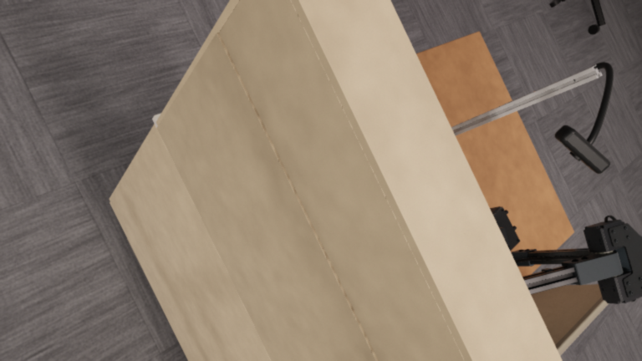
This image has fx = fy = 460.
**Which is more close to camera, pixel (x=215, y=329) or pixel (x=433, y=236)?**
Pixel (x=433, y=236)

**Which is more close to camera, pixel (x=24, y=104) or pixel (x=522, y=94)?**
Pixel (x=24, y=104)

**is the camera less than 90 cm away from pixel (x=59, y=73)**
No

